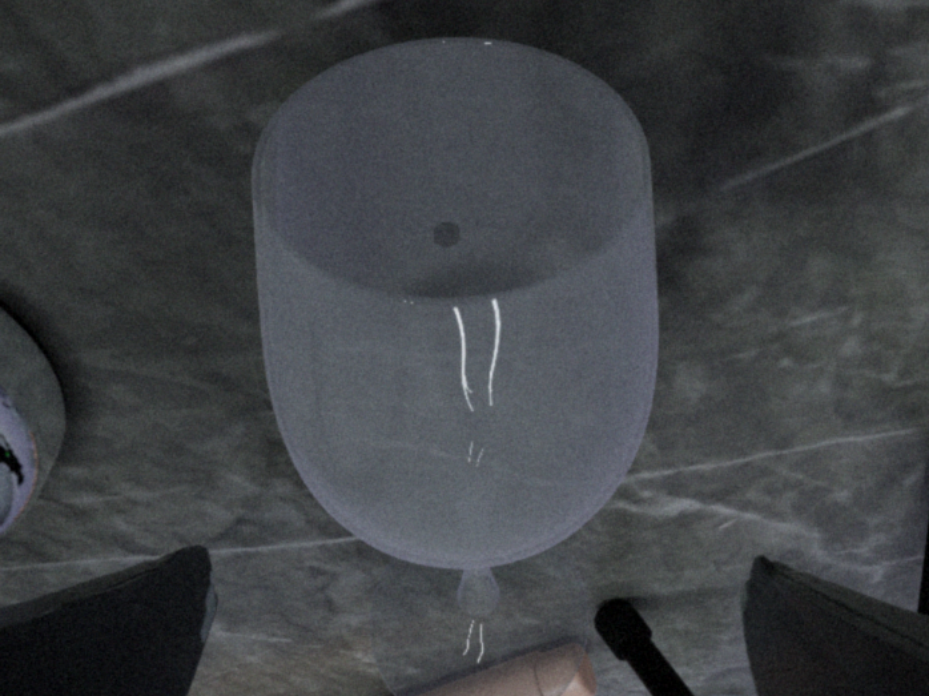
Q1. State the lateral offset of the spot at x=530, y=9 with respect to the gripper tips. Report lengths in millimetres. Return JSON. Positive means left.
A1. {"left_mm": -9}

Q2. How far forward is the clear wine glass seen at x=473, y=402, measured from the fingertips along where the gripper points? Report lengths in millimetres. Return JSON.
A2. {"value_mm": 6}

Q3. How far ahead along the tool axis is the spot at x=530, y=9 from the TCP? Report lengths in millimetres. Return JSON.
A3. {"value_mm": 73}

